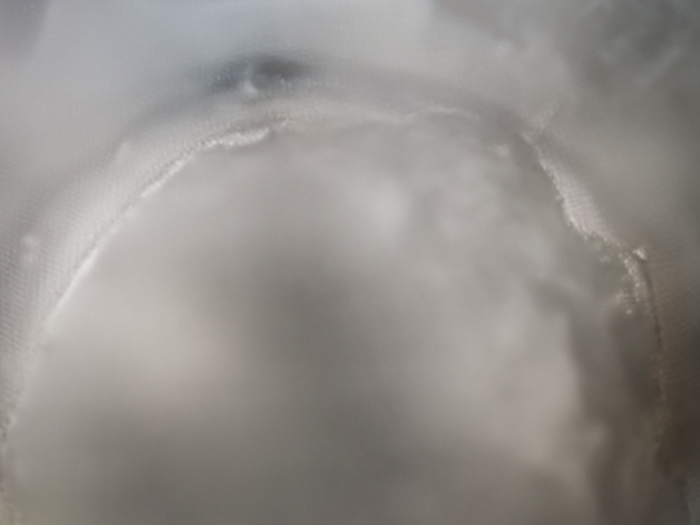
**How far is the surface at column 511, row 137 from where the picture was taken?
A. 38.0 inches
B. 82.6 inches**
A. 38.0 inches

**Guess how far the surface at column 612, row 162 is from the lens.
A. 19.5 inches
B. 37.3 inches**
B. 37.3 inches

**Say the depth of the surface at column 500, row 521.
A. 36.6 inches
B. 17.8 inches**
A. 36.6 inches

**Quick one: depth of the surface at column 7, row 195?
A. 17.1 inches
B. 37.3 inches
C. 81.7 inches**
B. 37.3 inches

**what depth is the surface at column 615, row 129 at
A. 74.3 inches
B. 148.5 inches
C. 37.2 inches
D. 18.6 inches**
C. 37.2 inches

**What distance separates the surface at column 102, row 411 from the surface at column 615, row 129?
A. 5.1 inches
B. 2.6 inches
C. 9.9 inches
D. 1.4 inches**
C. 9.9 inches

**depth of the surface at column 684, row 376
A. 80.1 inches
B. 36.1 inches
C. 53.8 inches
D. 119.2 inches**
B. 36.1 inches

